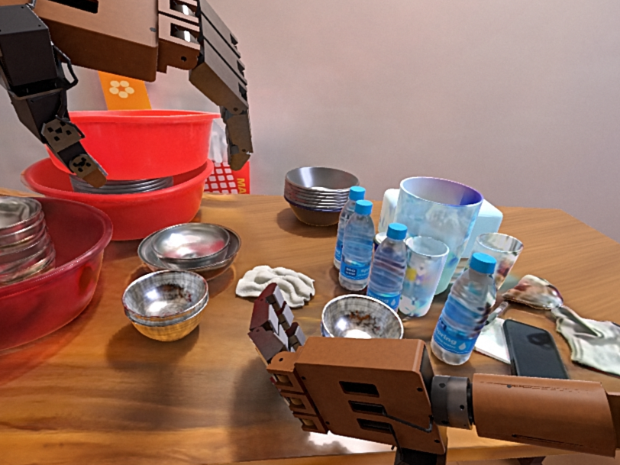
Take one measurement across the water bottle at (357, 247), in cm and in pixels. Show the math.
True size ≈ 17.6 cm
Opposite edges: (352, 290), (363, 200)
Size in the image = √((363 - 352)² + (290 - 200)²) = 91 px
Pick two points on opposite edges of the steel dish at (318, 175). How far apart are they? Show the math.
True size ≈ 19.8 cm
Opposite edges: (286, 179), (358, 179)
Size in the image = 358 - 286 = 72 px
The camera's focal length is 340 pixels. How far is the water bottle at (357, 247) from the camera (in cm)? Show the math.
Depth = focal length × true size / size in the image = 340 × 17.6 / 91 = 65.8 cm
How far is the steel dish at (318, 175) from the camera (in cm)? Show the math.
Depth = focal length × true size / size in the image = 340 × 19.8 / 72 = 93.5 cm
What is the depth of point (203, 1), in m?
0.347
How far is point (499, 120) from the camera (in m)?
1.423
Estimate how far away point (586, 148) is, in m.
1.516
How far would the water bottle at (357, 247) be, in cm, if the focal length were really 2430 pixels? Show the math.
Depth = focal length × true size / size in the image = 2430 × 17.6 / 91 = 470.0 cm
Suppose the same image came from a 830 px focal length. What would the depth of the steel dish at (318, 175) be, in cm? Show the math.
Depth = focal length × true size / size in the image = 830 × 19.8 / 72 = 228.2 cm
